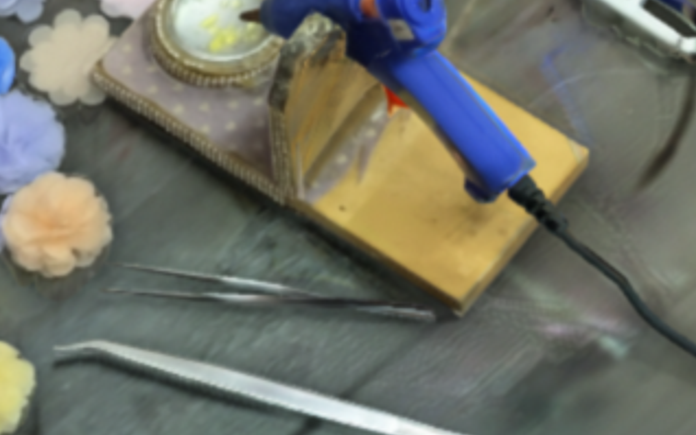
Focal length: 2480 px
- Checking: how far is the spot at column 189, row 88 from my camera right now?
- 116.1cm
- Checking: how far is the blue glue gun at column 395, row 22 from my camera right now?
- 104.1cm
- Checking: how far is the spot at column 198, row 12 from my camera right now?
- 117.7cm
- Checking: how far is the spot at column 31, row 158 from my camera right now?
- 115.0cm
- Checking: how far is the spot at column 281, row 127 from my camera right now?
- 108.2cm
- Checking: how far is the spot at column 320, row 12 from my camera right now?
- 108.0cm
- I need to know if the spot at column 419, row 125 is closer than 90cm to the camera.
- no
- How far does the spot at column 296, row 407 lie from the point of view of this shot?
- 109.0cm
